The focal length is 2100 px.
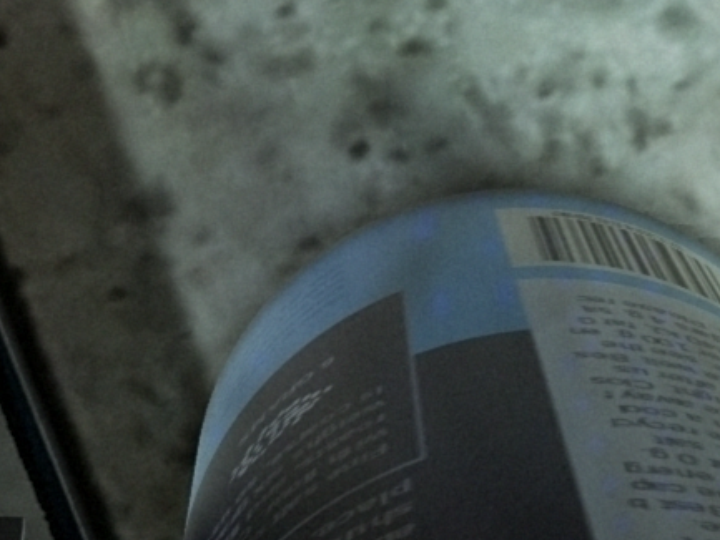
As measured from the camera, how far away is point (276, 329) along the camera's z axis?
9.98 inches

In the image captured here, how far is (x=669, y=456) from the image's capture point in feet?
0.589

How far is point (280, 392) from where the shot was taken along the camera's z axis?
22.9 cm

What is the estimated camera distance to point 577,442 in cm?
18.2

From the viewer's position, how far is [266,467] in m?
0.210

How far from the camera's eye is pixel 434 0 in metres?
0.260

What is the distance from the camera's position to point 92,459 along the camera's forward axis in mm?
277
